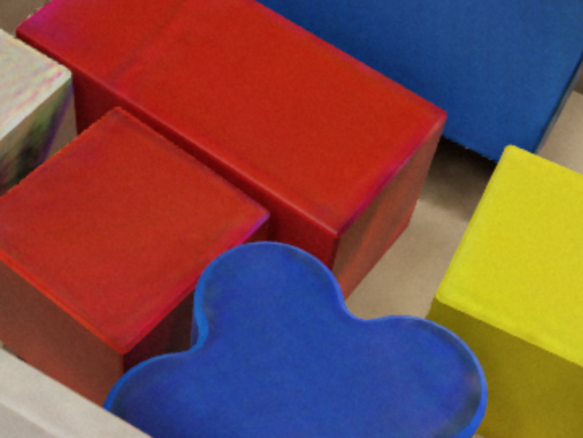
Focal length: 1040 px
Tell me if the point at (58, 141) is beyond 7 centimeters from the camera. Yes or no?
yes
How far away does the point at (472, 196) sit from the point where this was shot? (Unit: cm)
Somewhere near 18.0 centimeters.
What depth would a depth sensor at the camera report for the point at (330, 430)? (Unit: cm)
I'd estimate 11.0 centimeters.
